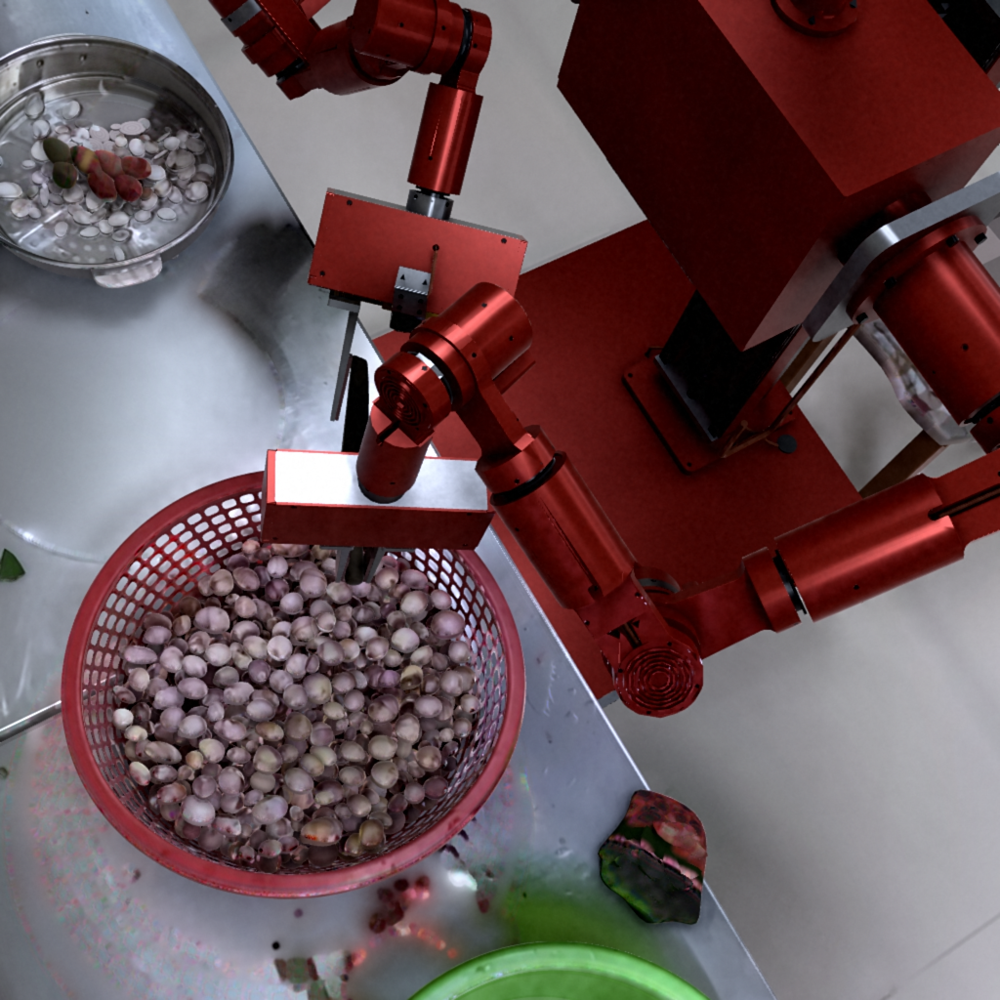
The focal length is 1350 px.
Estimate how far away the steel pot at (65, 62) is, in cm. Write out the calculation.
Real size ≈ 24.9 cm
Edges: (3, 160), (234, 160)
Size in the image = 234 − 3 = 231 px
Depth = focal length × real size ÷ size in the image = 1350 × 24.9 ÷ 231 = 145.5 cm
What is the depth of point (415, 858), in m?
1.086
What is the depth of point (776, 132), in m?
0.965
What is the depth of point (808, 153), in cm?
94.5
